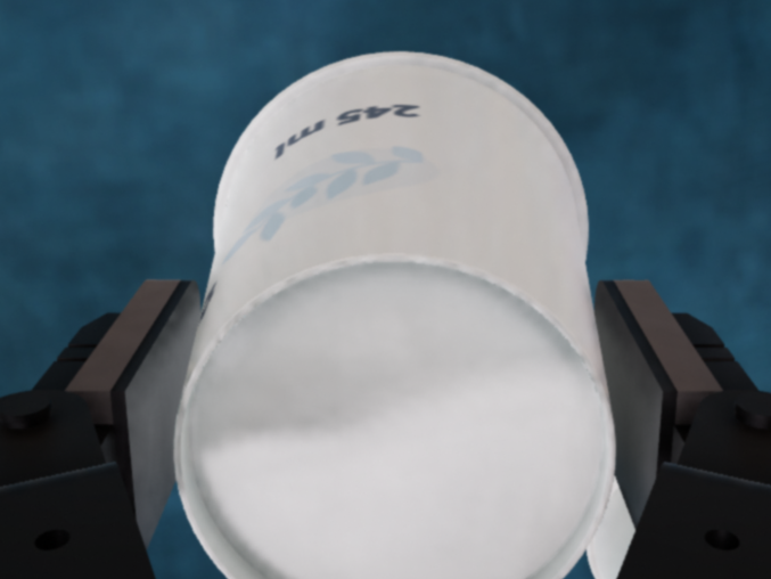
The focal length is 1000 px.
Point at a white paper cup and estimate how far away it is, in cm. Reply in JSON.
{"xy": [439, 238], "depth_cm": 11.7}
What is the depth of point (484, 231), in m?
0.12
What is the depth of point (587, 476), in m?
0.12
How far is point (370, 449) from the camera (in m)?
0.12
